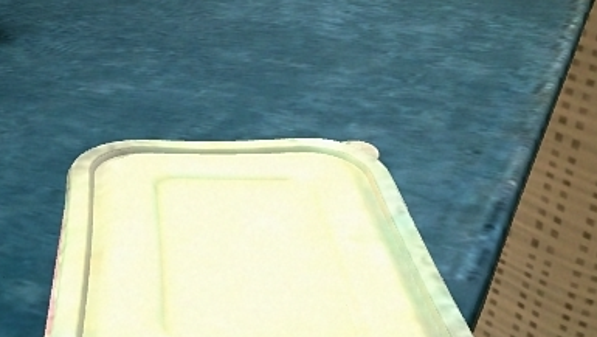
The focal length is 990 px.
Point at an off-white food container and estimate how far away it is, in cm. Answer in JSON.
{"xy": [376, 336], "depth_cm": 32.6}
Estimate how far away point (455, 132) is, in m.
0.599
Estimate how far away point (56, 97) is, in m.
0.610
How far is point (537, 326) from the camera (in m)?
1.239
